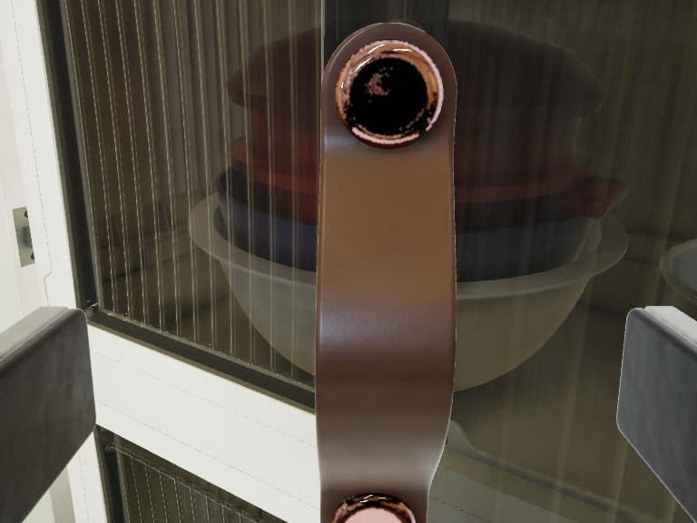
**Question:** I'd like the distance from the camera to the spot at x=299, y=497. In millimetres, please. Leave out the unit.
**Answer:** 285

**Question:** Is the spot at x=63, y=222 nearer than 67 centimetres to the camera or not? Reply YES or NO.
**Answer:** YES.

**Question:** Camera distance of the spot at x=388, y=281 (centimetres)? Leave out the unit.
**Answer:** 9.2

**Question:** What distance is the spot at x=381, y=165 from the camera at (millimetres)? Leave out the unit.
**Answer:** 96

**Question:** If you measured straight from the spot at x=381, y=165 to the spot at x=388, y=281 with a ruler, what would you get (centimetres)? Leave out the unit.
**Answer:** 1.7

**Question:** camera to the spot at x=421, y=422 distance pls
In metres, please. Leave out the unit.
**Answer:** 0.096

